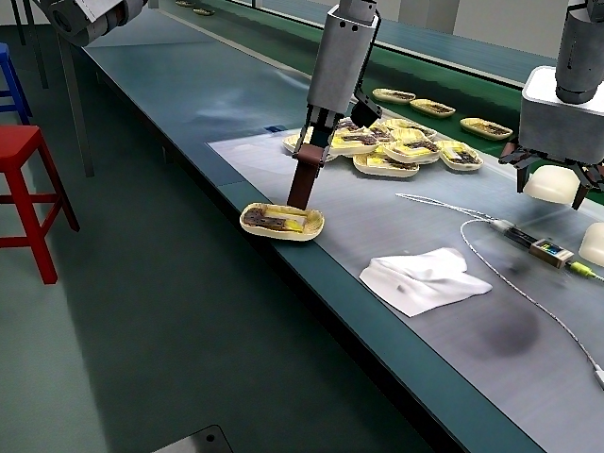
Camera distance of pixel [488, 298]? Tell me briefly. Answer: The depth is 18.9 inches.
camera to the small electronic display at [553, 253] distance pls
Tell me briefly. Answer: Estimated at 21.1 inches.
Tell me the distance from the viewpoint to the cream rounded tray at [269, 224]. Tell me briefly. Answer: The camera is 21.6 inches from the cream rounded tray at [269, 224].
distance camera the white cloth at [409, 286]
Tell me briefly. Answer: Somewhere near 19.0 inches.
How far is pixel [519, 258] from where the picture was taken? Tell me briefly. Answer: About 21.5 inches from the camera.
